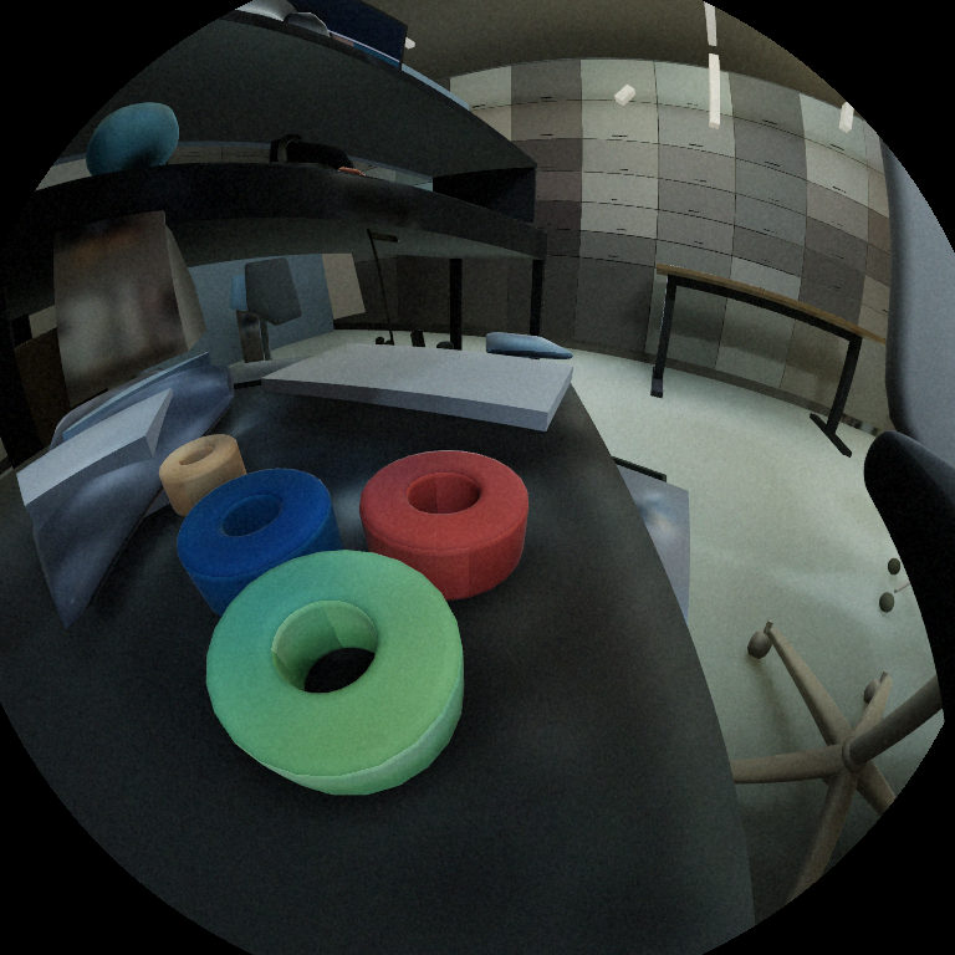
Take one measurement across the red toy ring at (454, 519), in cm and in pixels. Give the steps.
Real span ≈ 3.5 cm
Edges: (378, 471), (519, 560)
Span in the image = √((519 - 378)² + (560 - 471)²) = 167 px
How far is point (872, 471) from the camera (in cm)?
18.0
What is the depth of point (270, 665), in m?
0.04
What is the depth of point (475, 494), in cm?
7.8
